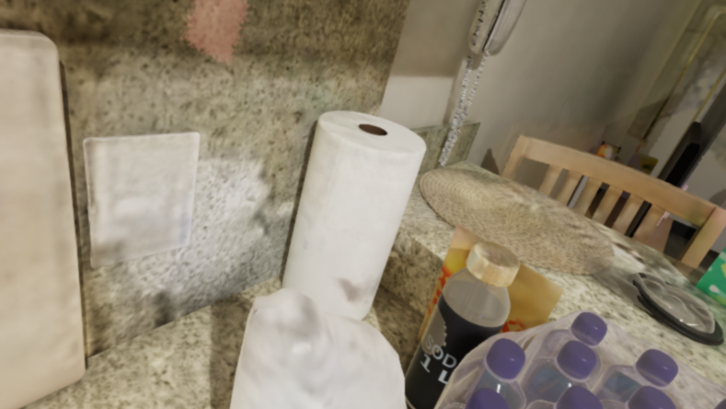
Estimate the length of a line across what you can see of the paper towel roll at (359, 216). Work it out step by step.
Physical size ≈ 13.8 cm
Opposite edges: (300, 197), (397, 229)
Size in the image = sqrt((397 - 300)^2 + (229 - 197)^2) = 102 px
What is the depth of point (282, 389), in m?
0.28
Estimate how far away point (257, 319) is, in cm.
28.1
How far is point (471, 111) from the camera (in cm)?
100.8
